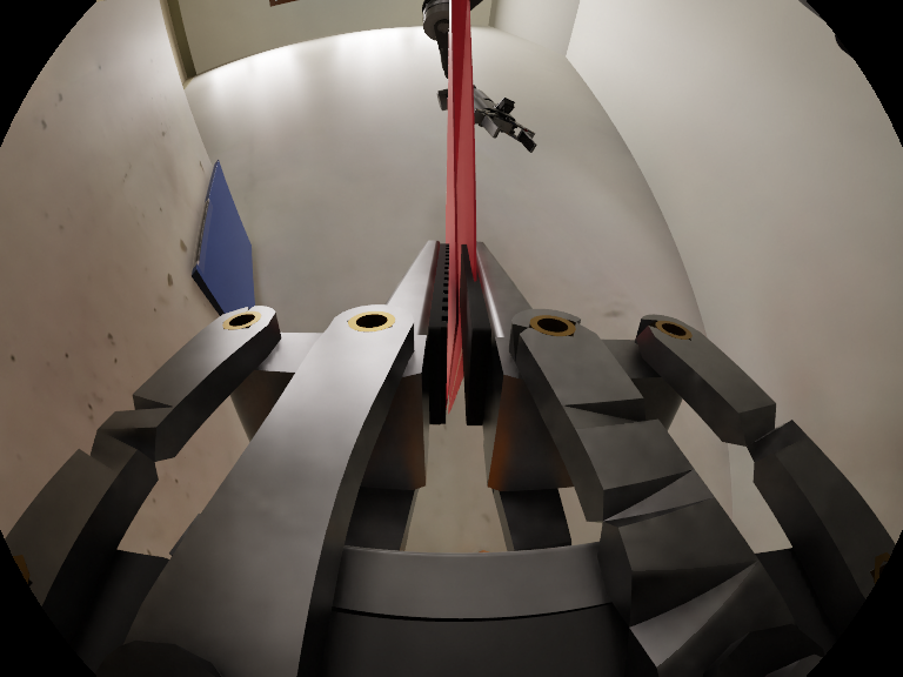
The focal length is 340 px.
What left/right and up/down correction puts pixel column 160, row 220 dead ahead of the jaws?
left 325 mm, up 26 mm
does pixel column 212, row 444 fall within 400 mm of gripper tips
(Y/N)
Y
how far ahead along the gripper direction is pixel column 141, row 268
~112 mm
